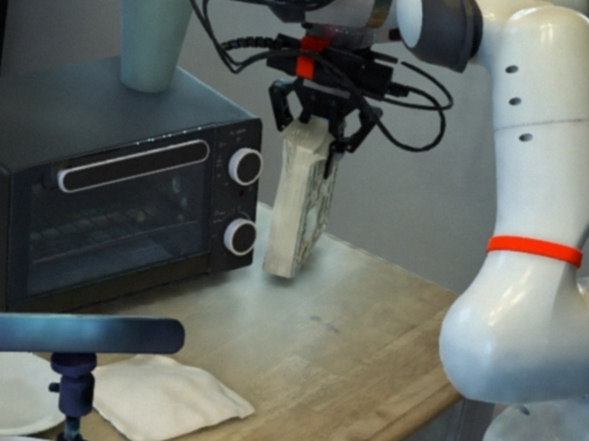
The depth at the white napkin seen at (137, 405) is 2.42 m.
The depth at the napkin holder seen at (317, 181) is 2.68 m.
The depth at the spot at (464, 304) is 2.01 m.
The depth at the spot at (271, 349) is 2.59 m.
The depth at the black toaster oven seen at (77, 157) is 2.47 m.
The depth at the spot at (121, 61) is 2.65 m.
In the real scene, the spot at (95, 178) and the napkin holder seen at (317, 181) are separated by 0.34 m, point to point.
Of the spot at (95, 178) and the spot at (506, 400), the lower depth value goes to the spot at (506, 400).
